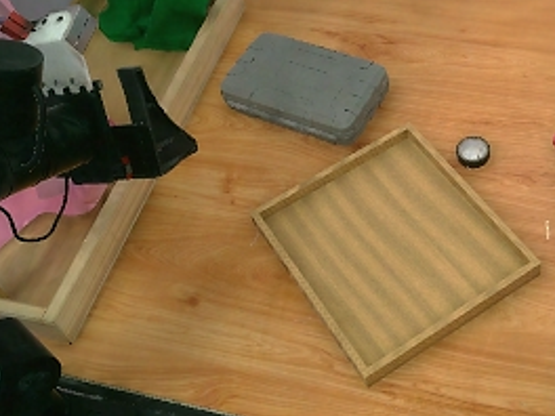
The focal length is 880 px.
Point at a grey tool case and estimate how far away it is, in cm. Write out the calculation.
Pixel: (293, 82)
Edge pixels: (233, 65), (375, 109)
Span in the image = sqrt((375 - 233)^2 + (109 - 65)^2) = 149 px
Real span ≈ 20.3 cm
Distance = focal length * real span / span in the image = 880 * 20.3 / 149 = 119.9 cm
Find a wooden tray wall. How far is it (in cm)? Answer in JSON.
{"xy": [528, 257], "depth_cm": 97.3}
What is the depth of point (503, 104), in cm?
115.0
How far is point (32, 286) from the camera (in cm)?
103.0
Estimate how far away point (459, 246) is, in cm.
101.0
